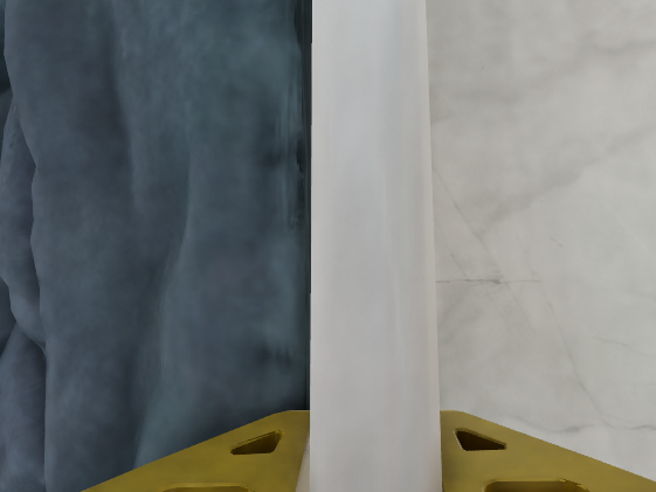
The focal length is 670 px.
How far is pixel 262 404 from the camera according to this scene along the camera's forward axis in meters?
0.098

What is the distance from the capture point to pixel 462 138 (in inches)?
8.70

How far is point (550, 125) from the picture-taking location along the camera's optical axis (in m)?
0.212

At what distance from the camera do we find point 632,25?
0.666 ft

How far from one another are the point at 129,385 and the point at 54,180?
0.137 feet

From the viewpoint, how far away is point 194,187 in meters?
0.102

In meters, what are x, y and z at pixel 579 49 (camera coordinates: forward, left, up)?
(0.208, -0.081, 0.063)

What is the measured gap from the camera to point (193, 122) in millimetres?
102

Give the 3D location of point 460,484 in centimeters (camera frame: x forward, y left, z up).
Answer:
(6.8, -1.4, -2.4)

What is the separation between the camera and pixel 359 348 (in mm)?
65

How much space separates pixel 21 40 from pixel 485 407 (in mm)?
172

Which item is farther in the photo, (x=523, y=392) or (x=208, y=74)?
(x=523, y=392)

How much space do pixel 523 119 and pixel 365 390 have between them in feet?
0.563

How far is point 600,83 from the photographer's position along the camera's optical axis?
207 mm

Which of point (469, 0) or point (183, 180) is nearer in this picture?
point (183, 180)

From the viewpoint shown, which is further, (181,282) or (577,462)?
(181,282)

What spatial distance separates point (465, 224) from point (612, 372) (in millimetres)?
67
